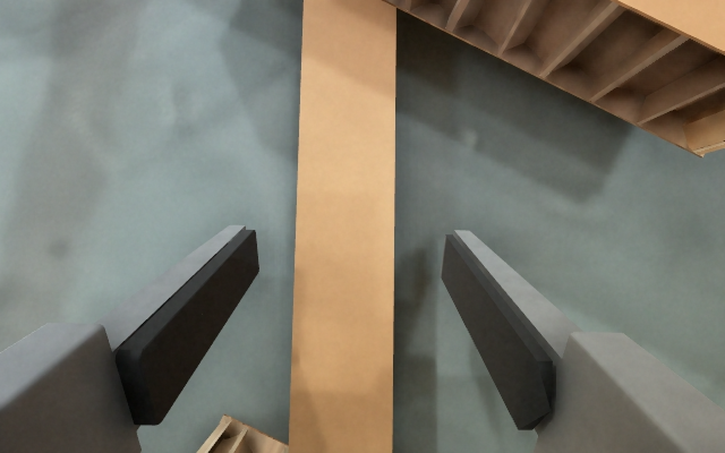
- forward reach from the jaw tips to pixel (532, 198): 2.9 cm.
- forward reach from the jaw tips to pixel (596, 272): 1.9 cm.
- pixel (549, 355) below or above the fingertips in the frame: Below.
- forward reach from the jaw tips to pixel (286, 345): 0.9 cm.
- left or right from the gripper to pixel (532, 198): Right.
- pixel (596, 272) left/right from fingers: Right: 8.4 cm.
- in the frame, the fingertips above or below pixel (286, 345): Above.
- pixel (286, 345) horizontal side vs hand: Left.
